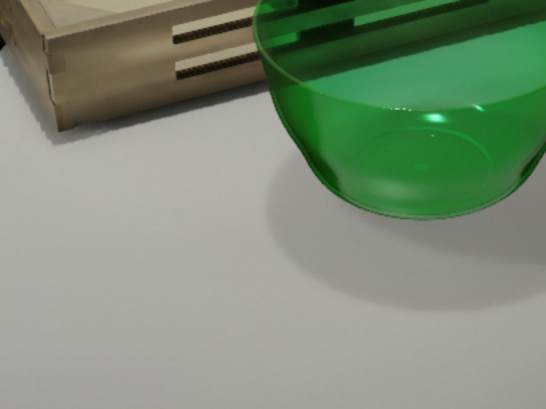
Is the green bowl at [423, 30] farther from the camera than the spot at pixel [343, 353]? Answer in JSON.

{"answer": true}

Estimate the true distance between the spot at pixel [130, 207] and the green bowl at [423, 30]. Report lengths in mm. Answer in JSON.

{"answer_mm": 168}

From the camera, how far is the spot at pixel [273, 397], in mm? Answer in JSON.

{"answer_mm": 716}

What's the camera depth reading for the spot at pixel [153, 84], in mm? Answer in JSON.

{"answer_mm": 884}

